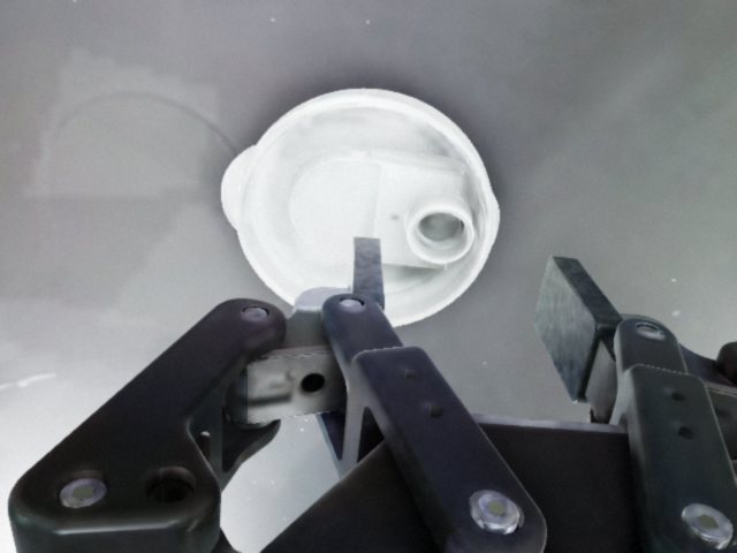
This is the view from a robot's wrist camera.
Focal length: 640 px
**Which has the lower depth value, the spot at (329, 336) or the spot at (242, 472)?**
the spot at (329, 336)

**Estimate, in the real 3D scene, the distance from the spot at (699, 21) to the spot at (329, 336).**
about 15.9 cm

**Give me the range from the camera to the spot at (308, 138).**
about 21.3 cm

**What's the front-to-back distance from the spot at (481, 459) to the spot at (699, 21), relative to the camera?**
about 11.3 cm

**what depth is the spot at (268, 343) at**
about 11.3 cm

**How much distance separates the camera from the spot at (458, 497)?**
about 7.5 cm

